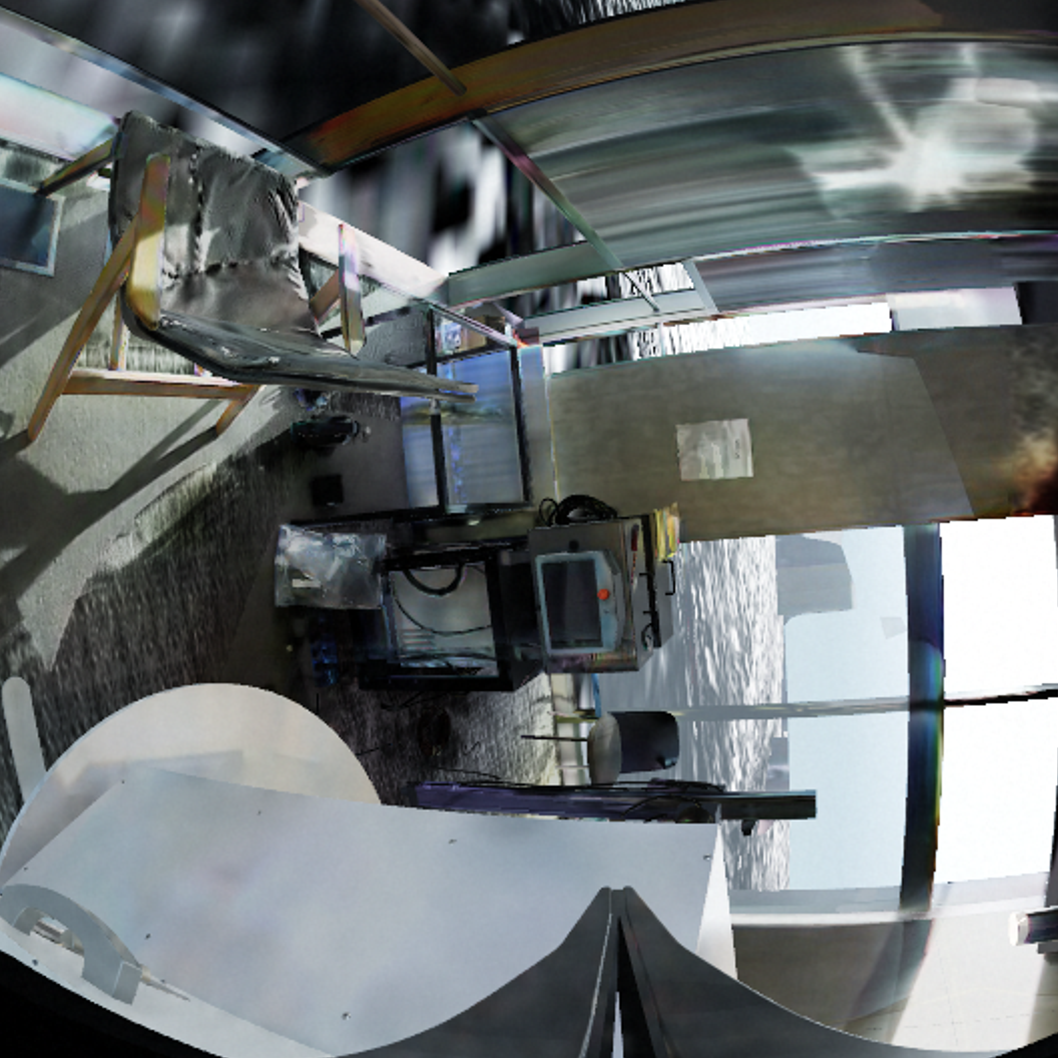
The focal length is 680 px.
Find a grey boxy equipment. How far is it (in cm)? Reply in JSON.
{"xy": [564, 596], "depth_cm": 195.2}
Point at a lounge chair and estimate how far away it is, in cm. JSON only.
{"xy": [209, 219], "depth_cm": 126.9}
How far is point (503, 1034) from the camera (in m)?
0.045
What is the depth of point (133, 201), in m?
1.050
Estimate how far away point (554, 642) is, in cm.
197.7
